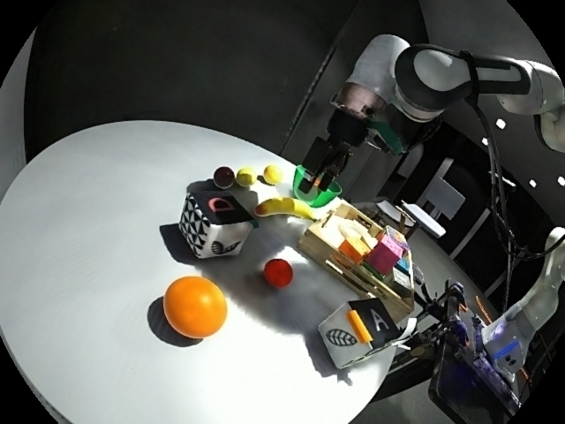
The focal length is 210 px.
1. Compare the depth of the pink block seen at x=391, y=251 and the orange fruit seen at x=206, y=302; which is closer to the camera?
The orange fruit
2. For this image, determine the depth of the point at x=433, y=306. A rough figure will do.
51 centimeters
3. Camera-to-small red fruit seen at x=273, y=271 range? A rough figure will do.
30 centimeters
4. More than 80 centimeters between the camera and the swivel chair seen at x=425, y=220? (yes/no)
Yes
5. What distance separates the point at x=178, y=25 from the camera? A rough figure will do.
55 centimeters
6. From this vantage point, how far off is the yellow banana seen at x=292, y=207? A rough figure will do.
51 centimeters
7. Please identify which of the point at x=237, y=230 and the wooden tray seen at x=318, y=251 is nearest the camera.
The point at x=237, y=230
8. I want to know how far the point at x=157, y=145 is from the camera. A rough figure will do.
52 centimeters
